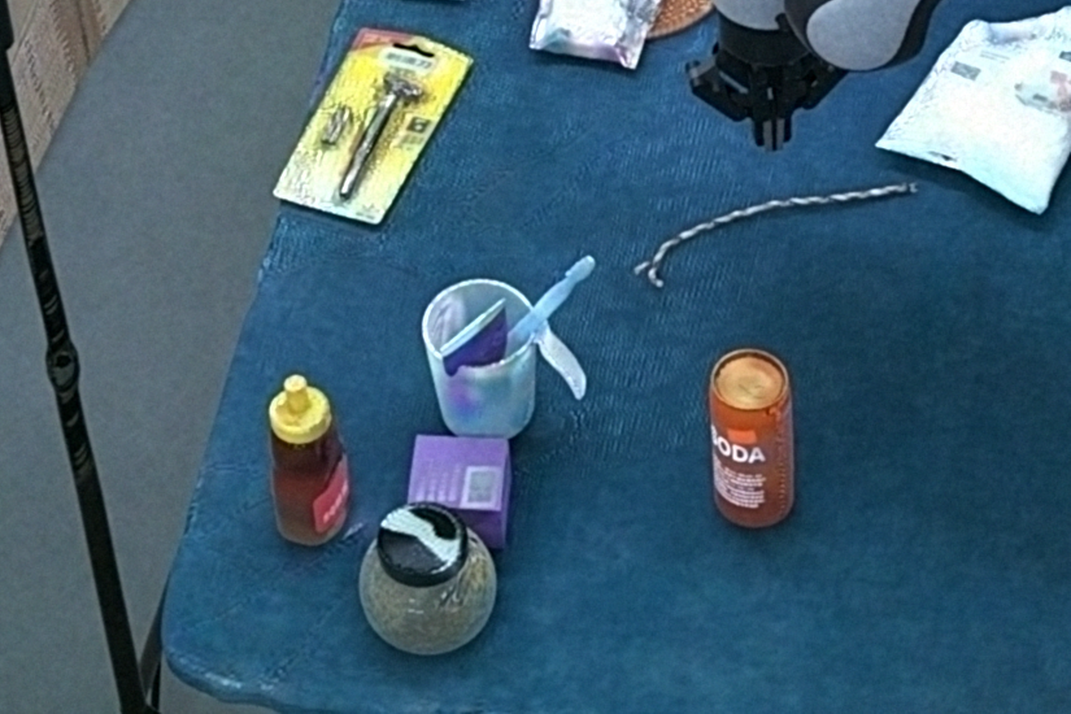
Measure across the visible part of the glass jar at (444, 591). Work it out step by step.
Physical span ≈ 9.6 cm
Edges: (361, 602), (495, 585)
Apparent span = √((495 − 361)² + (602 − 585)²) = 135 px
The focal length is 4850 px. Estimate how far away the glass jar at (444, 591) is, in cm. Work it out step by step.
Distance = focal length × physical span ÷ apparent span = 4850 × 9.6 ÷ 135 = 344.9 cm
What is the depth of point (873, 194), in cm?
369.3
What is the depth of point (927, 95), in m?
3.714
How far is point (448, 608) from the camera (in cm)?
340.6
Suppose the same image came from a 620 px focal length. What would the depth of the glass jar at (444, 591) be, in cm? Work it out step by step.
Distance = focal length × physical span ÷ apparent span = 620 × 9.6 ÷ 135 = 44.1 cm
